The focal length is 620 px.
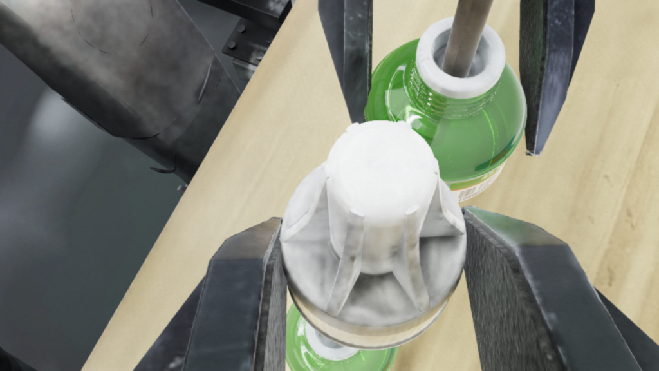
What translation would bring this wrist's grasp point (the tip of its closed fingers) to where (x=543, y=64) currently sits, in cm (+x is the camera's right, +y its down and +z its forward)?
(5.1, -4.2, 6.1)

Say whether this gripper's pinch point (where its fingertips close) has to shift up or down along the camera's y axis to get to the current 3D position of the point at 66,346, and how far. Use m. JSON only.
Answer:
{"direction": "down", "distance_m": 0.231}

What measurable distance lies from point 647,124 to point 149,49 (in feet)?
0.922

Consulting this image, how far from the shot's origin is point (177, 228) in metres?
0.287

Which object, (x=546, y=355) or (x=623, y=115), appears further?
(x=623, y=115)

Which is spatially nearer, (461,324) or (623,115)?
(461,324)

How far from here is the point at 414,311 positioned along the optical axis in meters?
0.083

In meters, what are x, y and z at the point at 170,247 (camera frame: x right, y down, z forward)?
(-0.073, 0.028, 0.284)

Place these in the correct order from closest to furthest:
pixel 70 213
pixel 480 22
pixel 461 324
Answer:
pixel 480 22
pixel 461 324
pixel 70 213

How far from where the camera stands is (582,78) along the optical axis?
0.298 m

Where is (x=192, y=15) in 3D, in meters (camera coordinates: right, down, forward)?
(-0.244, -0.302, 1.111)

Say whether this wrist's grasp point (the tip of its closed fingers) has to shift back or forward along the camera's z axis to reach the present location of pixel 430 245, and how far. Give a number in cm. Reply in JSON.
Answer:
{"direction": "back", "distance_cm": 2.0}

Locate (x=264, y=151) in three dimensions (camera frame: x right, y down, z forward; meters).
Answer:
(-0.031, -0.016, 0.297)

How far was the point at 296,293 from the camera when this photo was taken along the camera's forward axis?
8.8 cm

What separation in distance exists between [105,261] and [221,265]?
96.2 cm

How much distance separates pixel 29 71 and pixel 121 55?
837 millimetres

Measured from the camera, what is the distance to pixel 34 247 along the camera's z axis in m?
0.985

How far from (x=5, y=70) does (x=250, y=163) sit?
3.231ft

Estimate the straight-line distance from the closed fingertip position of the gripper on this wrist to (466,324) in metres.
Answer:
0.173

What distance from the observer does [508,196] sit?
0.922 ft

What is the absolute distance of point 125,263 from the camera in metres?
0.965

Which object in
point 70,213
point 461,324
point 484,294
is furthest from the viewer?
point 70,213

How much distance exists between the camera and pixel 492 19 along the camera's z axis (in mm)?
312

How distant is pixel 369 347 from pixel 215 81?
360 millimetres

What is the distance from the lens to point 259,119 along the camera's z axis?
0.994 feet

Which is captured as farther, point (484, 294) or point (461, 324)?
point (461, 324)

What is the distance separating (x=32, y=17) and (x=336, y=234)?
1.057 ft
